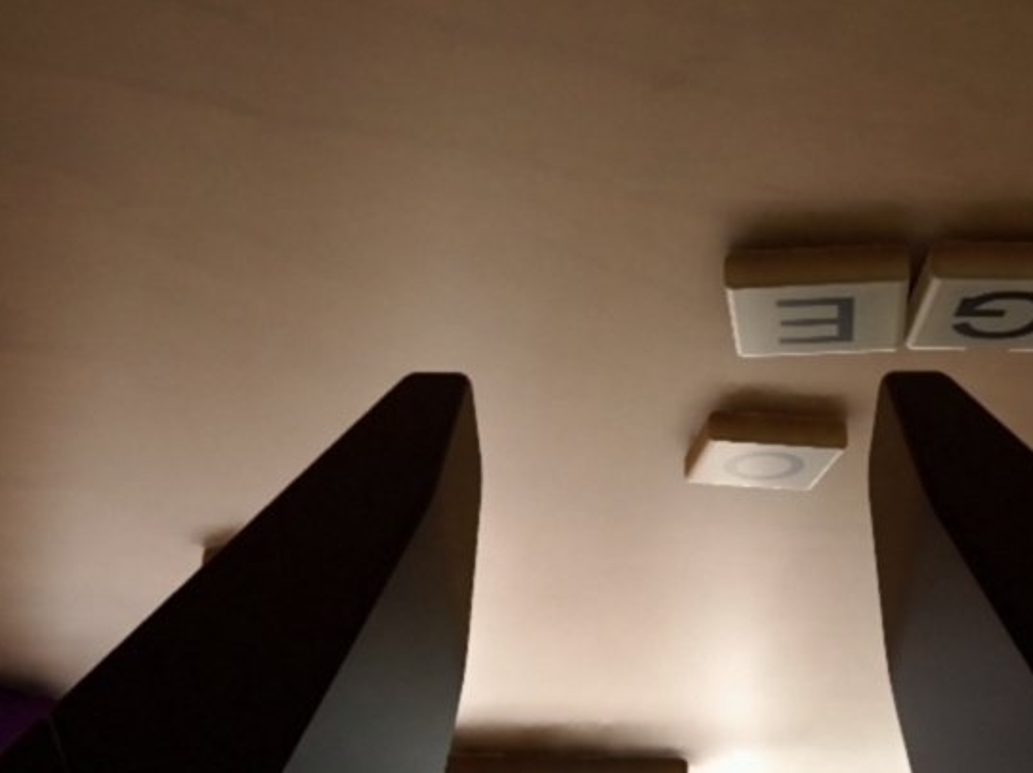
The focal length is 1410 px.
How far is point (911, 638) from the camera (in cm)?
8.1
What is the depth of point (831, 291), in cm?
14.3
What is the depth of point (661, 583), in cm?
26.1
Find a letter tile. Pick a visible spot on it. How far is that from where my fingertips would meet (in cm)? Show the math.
Where the fingertips would meet: at (675, 408), depth ~ 9.3 cm
Letter tile: at (791, 443), depth ~ 18.3 cm
Forward = object depth - fingertip depth = 18.3 - 9.3 = 9.0 cm
Right of the fingertips ~ 1.6 cm
Down from the fingertips ~ 1.1 cm
Distance = sqrt(forward**2 + right**2 + down**2) = sqrt(9.0**2 + 1.6**2 + 1.1**2) = 9.2 cm
